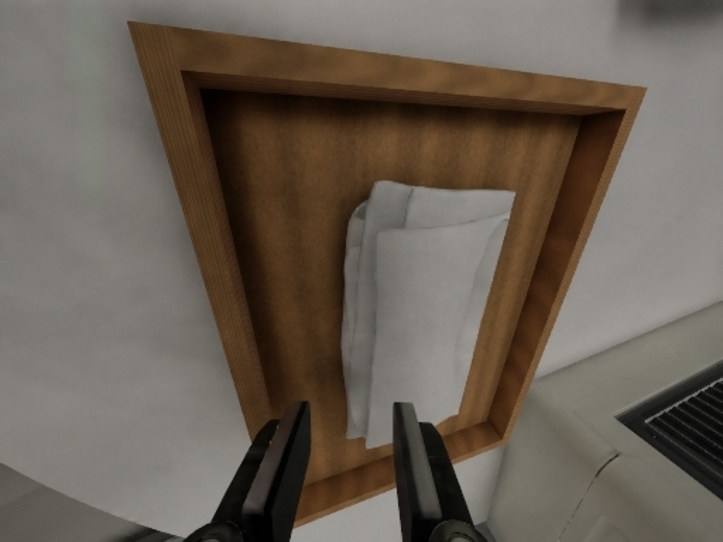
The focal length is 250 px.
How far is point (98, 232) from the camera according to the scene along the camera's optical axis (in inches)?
3.41

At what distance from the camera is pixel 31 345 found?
0.309ft

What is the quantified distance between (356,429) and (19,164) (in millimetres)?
180

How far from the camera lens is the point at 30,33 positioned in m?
0.066

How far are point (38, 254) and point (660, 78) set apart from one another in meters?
0.295

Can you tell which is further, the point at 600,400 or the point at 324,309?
the point at 600,400

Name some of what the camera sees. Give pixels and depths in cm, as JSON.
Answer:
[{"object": "wooden tray", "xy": [256, 74], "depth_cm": 6.4}]

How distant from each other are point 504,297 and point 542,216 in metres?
0.051

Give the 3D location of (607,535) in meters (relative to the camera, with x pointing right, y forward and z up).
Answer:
(0.178, 0.177, -0.191)

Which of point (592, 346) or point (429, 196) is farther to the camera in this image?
point (592, 346)

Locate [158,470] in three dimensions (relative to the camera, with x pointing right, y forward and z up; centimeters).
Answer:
(-11.2, 13.6, -11.1)

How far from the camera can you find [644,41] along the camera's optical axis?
0.402 ft

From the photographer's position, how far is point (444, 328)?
0.435ft

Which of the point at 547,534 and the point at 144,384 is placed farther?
the point at 547,534

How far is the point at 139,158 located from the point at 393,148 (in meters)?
0.089

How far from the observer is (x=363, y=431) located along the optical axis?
0.152m

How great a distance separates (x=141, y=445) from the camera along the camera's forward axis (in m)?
0.126

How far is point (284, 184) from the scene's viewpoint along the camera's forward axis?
3.60 inches
